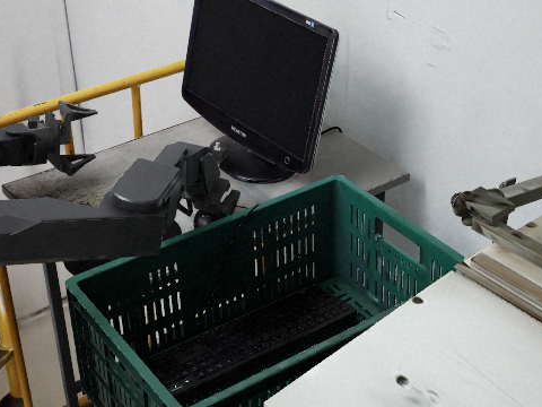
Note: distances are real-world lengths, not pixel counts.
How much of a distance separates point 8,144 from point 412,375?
983 mm

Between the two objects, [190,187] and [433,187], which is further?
[433,187]

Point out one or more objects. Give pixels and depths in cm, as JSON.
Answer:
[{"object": "black keyboard", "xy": [216, 361], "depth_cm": 176.7}, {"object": "black monitor", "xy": [232, 58], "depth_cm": 208.8}]

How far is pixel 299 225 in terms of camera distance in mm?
1902

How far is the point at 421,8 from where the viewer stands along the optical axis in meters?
1.996

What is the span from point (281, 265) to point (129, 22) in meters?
1.413

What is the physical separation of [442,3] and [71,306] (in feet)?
3.084

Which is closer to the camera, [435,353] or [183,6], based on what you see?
[435,353]

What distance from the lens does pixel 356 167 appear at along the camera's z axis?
2.132 m

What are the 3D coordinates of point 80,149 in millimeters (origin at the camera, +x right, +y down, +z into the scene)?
(-734, -207, 3719)

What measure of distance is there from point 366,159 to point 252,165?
0.852 ft

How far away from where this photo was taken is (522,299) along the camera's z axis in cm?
144.1

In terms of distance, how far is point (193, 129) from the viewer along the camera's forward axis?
2.293 metres

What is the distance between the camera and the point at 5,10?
3282 mm

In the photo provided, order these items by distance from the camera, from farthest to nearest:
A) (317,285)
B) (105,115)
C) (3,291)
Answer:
1. (105,115)
2. (3,291)
3. (317,285)

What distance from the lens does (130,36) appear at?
308.2 cm

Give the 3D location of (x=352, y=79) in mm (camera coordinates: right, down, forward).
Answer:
(190, -288, 2257)

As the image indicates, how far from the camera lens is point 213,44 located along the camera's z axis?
2129 mm
